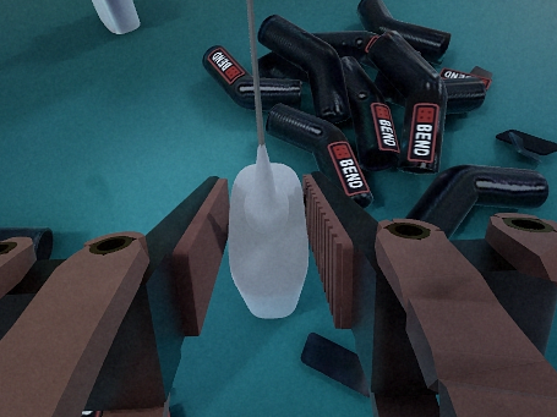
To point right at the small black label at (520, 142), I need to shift 15.7 cm right and 1.2 cm up.
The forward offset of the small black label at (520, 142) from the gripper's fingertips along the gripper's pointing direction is 7.7 cm.
